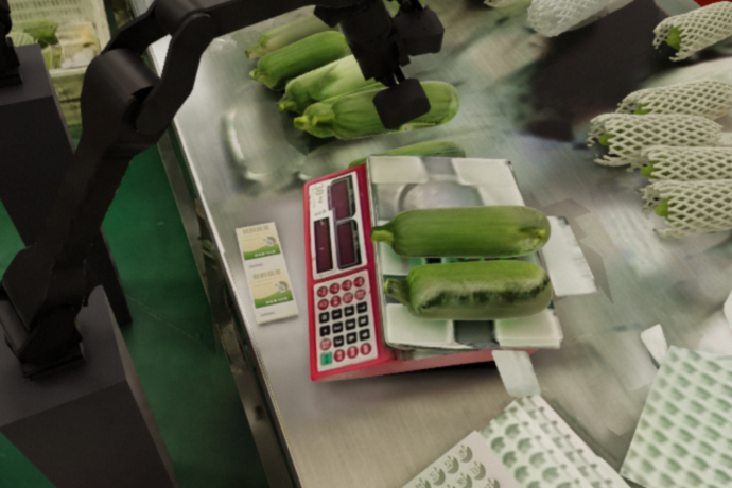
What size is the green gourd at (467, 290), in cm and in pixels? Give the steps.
Real size: about 19.5 cm
Edges: (384, 290), (552, 290)
Size in pixels = 552 - 384 = 168 px
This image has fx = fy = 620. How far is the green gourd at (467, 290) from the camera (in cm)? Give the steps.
Depth = focal length * real size / size in pixels = 620 * 19.5 / 168 = 72.0 cm
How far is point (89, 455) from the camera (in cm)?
86.4
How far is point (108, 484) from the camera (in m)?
0.98
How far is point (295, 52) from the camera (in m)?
1.06
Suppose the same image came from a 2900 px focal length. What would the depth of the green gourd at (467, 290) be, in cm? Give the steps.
Depth = focal length * real size / size in pixels = 2900 * 19.5 / 168 = 336.6 cm
